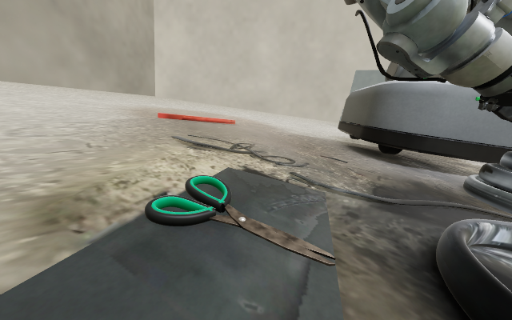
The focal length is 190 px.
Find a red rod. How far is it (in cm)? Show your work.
Location: (164, 116)
Opposite edges: (157, 115), (235, 122)
Size in pixels = sqrt((235 - 157)^2 + (122 - 115)^2) = 78 px
Real size: about 38.9 cm
Depth = focal length * real size / size in pixels = 190 * 38.9 / 78 = 94.8 cm
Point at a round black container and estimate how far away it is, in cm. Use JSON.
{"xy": [482, 298], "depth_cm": 12.1}
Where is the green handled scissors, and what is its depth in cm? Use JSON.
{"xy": [257, 228], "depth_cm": 17.4}
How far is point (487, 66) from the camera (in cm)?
26.4
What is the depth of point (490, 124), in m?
0.522
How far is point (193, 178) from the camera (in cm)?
25.1
